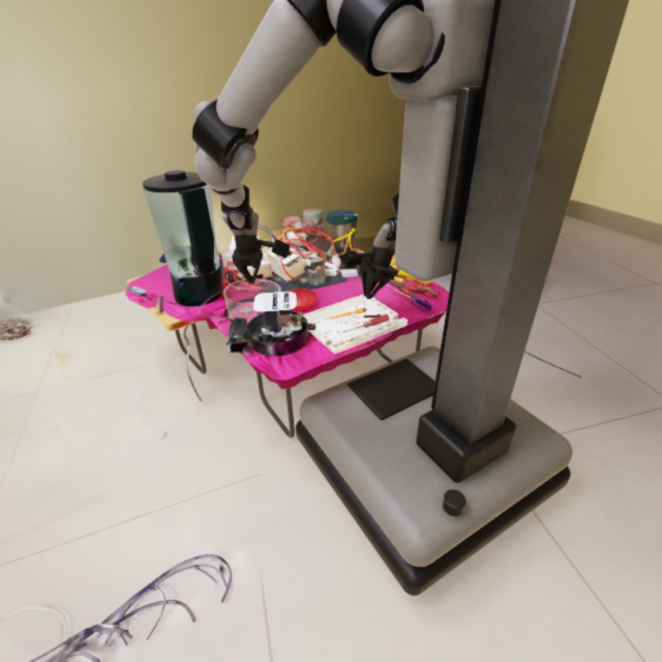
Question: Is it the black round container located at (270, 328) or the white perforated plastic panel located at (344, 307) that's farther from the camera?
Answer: the white perforated plastic panel

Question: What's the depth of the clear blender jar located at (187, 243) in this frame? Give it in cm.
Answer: around 109.6 centimetres

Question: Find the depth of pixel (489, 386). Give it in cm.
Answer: around 72.3 centimetres

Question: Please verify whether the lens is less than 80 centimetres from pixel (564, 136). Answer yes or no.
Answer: yes

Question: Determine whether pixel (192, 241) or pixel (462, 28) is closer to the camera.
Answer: pixel (462, 28)

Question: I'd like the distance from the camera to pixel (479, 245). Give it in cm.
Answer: around 62.2 centimetres

